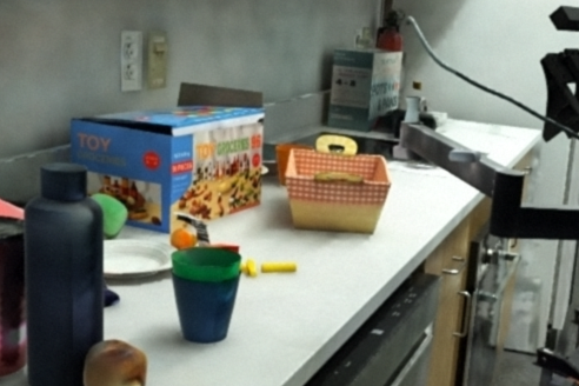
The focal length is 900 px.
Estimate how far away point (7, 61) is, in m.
1.38
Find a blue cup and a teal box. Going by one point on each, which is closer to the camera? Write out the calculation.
Blue cup: pixel (207, 308), depth ≈ 100.8 cm
Teal box: pixel (373, 97), depth ≈ 272.7 cm
Compare the depths: 100.8 < 272.7
Closer to the camera: blue cup
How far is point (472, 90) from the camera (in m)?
3.26
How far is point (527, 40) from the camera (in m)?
3.18
